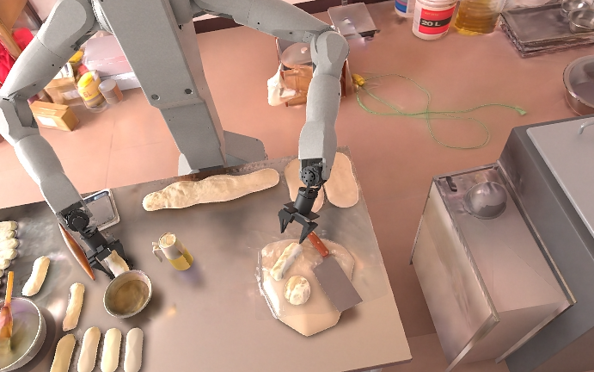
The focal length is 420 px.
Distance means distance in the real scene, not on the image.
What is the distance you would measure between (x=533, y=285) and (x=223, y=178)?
1.127 metres

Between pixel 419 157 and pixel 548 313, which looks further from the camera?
pixel 419 157

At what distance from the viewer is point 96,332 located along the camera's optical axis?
1329 mm

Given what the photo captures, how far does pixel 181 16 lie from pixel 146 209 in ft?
2.316

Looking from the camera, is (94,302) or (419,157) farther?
(419,157)

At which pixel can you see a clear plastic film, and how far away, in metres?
(272,294), 1.330 metres

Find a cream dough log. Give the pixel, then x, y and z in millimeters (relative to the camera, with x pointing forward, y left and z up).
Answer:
[88,350], at (1292, 644, -509)

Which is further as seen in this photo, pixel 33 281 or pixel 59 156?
pixel 59 156

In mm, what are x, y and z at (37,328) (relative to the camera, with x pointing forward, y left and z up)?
(1362, 847, -464)

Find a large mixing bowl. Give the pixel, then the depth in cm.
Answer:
[23,315], 139.3 cm

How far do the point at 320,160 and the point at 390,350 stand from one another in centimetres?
60.3

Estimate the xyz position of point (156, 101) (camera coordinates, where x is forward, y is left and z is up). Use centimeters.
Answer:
(150.7, 50.3, 30.4)

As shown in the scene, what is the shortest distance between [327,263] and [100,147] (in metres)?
2.249

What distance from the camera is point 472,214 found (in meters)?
1.508

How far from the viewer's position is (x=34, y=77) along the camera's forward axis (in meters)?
1.368

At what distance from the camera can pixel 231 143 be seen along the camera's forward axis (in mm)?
2251

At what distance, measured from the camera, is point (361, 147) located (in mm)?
2733

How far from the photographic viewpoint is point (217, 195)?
158.1 cm

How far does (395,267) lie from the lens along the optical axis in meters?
2.236

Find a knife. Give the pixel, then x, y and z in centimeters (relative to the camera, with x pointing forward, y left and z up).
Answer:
[327, 279], at (131.7, -9.7, -29.2)

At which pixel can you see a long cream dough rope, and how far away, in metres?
(199, 189), 1.598 metres

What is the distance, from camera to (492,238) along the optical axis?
4.788 feet
